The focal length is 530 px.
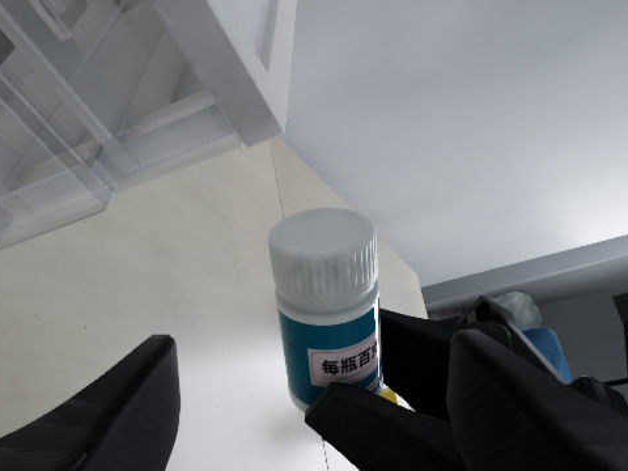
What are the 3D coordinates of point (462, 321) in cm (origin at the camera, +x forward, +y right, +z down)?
(27.7, 7.7, 4.4)

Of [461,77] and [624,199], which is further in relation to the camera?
[624,199]

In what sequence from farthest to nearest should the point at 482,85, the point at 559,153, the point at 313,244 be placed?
the point at 559,153, the point at 482,85, the point at 313,244

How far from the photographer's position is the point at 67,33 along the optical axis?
19.0 centimetres

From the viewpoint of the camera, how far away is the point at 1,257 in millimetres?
349

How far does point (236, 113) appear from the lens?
213 mm

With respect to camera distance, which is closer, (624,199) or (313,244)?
(313,244)

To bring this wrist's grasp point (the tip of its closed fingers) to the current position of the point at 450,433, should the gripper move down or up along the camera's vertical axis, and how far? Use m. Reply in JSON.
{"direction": "down", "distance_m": 0.034}

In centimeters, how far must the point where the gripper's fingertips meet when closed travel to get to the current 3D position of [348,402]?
5.9

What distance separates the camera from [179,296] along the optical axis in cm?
53.2

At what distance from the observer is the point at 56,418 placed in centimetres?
7.9

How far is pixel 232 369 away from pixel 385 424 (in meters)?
0.434

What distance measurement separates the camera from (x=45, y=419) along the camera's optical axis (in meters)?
0.079

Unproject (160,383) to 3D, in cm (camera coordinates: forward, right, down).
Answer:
(10.4, -3.0, 2.9)

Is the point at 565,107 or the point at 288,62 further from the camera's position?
the point at 565,107

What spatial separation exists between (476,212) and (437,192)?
9.91 inches

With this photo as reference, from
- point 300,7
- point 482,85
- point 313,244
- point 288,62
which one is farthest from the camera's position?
point 482,85

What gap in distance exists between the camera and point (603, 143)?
1271mm

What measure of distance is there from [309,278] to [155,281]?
37.0 cm

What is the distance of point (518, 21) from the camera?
80.7 cm

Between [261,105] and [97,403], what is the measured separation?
0.492ft

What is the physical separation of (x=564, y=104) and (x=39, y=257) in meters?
1.013

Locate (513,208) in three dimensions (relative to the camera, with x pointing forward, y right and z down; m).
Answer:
(1.589, 0.590, -0.079)

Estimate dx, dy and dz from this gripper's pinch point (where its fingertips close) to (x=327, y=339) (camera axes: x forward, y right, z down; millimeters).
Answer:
(51, 4, 3)

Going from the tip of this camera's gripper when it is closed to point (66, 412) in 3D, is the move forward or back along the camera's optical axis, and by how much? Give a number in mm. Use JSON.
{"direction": "back", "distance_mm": 41}

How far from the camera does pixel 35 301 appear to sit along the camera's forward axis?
14.36 inches

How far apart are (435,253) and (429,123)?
0.909 metres
